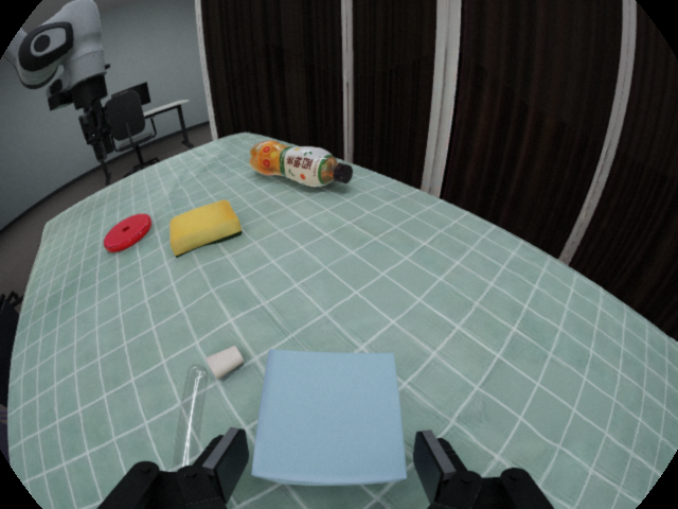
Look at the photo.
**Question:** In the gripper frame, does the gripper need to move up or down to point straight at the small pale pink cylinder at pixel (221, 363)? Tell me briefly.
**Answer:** You'd move up.

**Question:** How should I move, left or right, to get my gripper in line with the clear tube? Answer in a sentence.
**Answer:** Compared with the jaws, the clear tube is off to the left.

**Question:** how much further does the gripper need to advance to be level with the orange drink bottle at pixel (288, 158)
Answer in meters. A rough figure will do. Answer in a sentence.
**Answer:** Counting only the direction the gripper points, the orange drink bottle at pixel (288, 158) is ahead of the jaw tips by 0.28 meters.

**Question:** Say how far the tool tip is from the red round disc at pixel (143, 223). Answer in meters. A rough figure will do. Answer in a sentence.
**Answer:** The red round disc lies roughly 0.43 meters from the fingertips.

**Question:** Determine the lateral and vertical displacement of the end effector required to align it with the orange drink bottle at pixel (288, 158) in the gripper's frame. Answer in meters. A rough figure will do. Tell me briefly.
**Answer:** Go 0.08 meters to the left and 0.27 meters up.

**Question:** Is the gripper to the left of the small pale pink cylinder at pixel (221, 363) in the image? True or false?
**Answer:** false

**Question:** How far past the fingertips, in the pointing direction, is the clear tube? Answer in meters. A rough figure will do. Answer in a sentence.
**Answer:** The remaining forward travel before the fingers are even with the clear tube is 0.02 meters.

